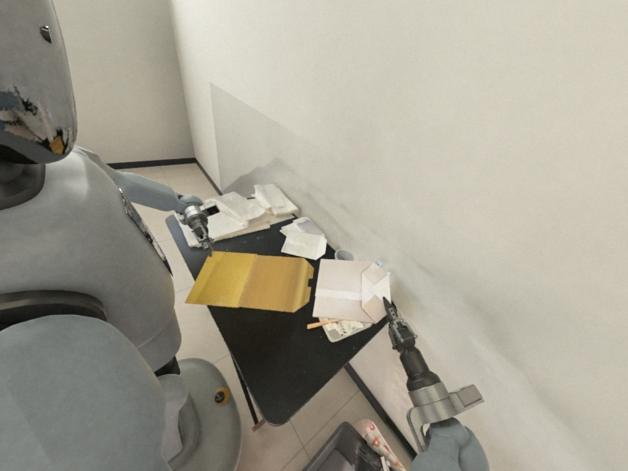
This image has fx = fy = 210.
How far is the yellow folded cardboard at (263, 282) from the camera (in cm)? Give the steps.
Real size ≈ 34.7 cm
Edges: (197, 276), (307, 286)
Size in pixels = sqrt((307 - 197)^2 + (286 - 276)^2) = 110 px
Distance from the camera = focal length * real size / size in pixels = 210 * 34.7 / 110 = 66.2 cm
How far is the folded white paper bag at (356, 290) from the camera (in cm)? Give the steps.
Real size ≈ 20.0 cm
Edges: (316, 286), (390, 294)
Size in pixels = sqrt((390 - 316)^2 + (294 - 286)^2) = 74 px
Distance from the camera = focal length * real size / size in pixels = 210 * 20.0 / 74 = 56.8 cm
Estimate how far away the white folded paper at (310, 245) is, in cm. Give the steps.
Real size ≈ 19.6 cm
Edges: (285, 240), (325, 249)
Size in pixels = sqrt((325 - 285)^2 + (249 - 240)^2) = 41 px
Distance from the camera = focal length * real size / size in pixels = 210 * 19.6 / 41 = 100.4 cm
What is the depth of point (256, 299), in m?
0.603
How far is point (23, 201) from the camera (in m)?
0.200
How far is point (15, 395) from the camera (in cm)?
12.2
